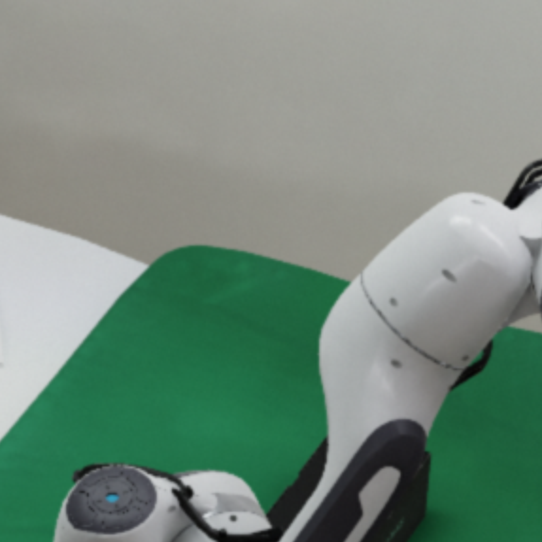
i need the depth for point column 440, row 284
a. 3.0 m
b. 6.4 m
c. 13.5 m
a
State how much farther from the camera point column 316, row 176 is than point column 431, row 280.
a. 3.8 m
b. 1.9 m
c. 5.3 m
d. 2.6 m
b
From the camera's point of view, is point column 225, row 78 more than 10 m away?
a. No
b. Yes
a
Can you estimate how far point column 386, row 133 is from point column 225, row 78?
0.2 m
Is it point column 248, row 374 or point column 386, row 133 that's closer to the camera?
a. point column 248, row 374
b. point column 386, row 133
a
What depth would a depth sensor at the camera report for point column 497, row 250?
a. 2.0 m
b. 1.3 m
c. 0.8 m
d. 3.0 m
d
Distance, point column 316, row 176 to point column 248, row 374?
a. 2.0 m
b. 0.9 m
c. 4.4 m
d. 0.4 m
b
